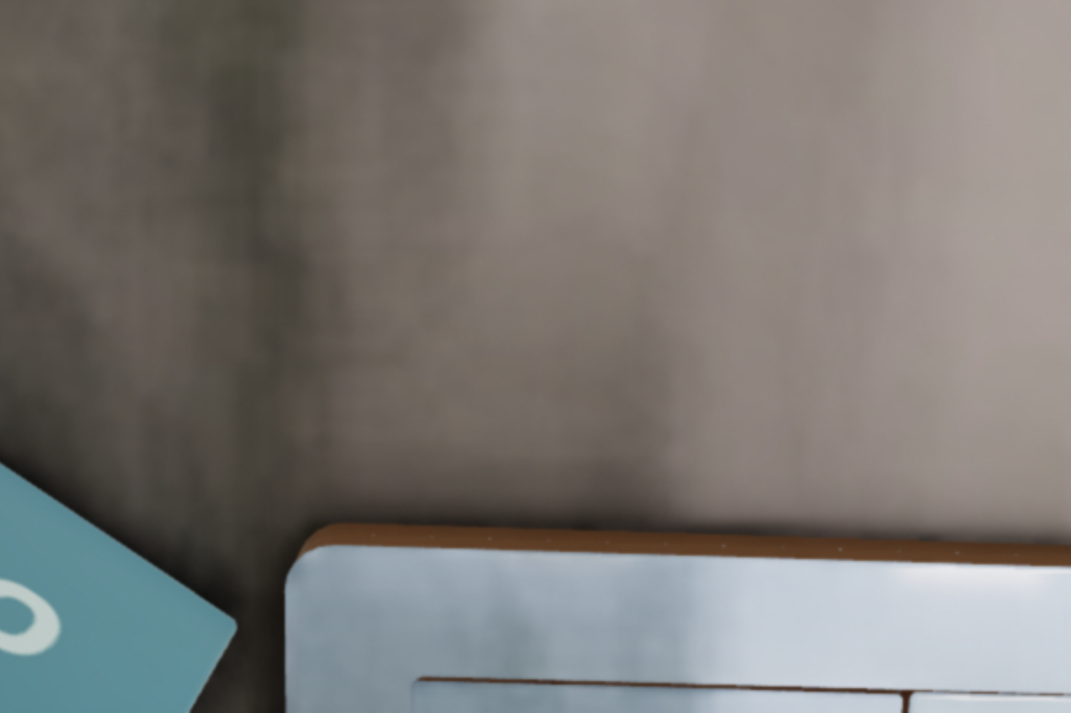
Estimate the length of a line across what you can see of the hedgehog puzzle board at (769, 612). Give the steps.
Actual size ≈ 1.2 cm
Edge pixels: (769, 536), (769, 686)
Size in pixels = 686 - 536 = 150 px
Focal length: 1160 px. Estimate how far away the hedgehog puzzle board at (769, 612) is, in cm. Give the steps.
Depth = focal length × actual size / size in pixels = 1160 × 1.2 / 150 = 9.3 cm
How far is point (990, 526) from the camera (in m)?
0.099
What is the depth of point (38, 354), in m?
0.094
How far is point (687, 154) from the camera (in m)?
0.092
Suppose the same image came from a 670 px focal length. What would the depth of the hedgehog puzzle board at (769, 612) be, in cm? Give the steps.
Depth = focal length × actual size / size in pixels = 670 × 1.2 / 150 = 5.4 cm
